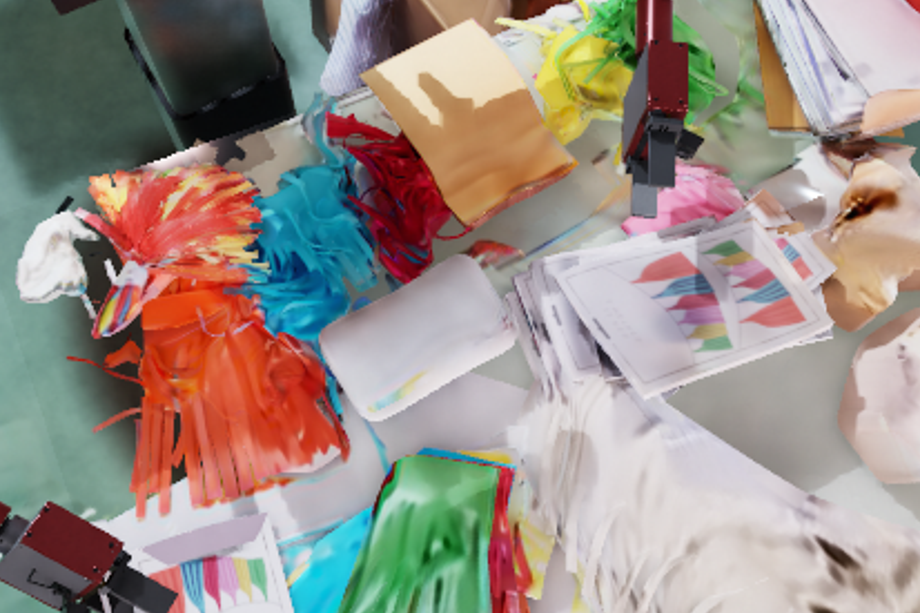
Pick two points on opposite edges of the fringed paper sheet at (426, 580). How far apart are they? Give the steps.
True size ≈ 14.8 cm
Edges: (354, 567), (487, 591)
Size in pixels = √((487 - 354)² + (591 - 567)²) = 135 px
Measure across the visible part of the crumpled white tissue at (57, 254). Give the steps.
True size ≈ 11.1 cm
Edges: (45, 303), (68, 211)
Size in pixels = √((68 - 45)² + (303 - 211)²) = 95 px
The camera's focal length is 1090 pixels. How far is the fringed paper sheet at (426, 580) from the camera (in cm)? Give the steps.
Depth = focal length × true size / size in pixels = 1090 × 14.8 / 135 = 119.5 cm
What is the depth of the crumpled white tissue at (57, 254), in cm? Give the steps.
Depth = focal length × true size / size in pixels = 1090 × 11.1 / 95 = 127.4 cm
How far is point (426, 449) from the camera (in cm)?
124.7
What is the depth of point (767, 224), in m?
1.325
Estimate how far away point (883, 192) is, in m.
1.346
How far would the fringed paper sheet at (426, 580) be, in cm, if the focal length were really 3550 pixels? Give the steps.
Depth = focal length × true size / size in pixels = 3550 × 14.8 / 135 = 389.2 cm
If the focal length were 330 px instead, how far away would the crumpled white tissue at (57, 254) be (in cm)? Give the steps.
Depth = focal length × true size / size in pixels = 330 × 11.1 / 95 = 38.6 cm
